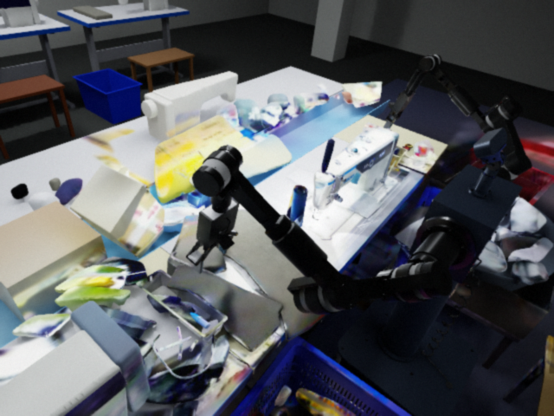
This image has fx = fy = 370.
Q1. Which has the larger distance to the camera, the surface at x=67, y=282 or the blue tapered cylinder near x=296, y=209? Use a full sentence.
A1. Between the surface at x=67, y=282 and the blue tapered cylinder near x=296, y=209, the one lying at greater depth is the blue tapered cylinder near x=296, y=209.

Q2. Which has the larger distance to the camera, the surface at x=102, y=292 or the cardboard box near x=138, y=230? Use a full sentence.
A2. Between the surface at x=102, y=292 and the cardboard box near x=138, y=230, the one lying at greater depth is the cardboard box near x=138, y=230.

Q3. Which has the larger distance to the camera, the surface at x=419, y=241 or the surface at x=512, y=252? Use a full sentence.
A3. Between the surface at x=419, y=241 and the surface at x=512, y=252, the one lying at greater depth is the surface at x=512, y=252.

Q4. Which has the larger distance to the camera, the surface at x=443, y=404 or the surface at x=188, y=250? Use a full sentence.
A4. Between the surface at x=443, y=404 and the surface at x=188, y=250, the one lying at greater depth is the surface at x=443, y=404.

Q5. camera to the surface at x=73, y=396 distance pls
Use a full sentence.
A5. The surface at x=73, y=396 lies at roughly 0.69 meters from the camera.

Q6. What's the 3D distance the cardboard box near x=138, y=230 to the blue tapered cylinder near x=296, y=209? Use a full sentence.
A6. The blue tapered cylinder near x=296, y=209 lies at a distance from the cardboard box near x=138, y=230 of about 0.57 meters.

